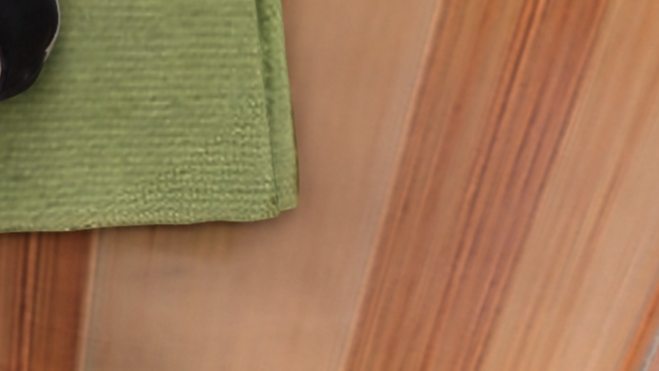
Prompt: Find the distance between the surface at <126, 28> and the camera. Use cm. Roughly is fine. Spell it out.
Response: thirteen centimetres

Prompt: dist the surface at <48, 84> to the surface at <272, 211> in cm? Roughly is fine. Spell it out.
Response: five centimetres

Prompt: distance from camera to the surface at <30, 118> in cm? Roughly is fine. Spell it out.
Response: fourteen centimetres

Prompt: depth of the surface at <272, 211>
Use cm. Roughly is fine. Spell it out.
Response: fifteen centimetres

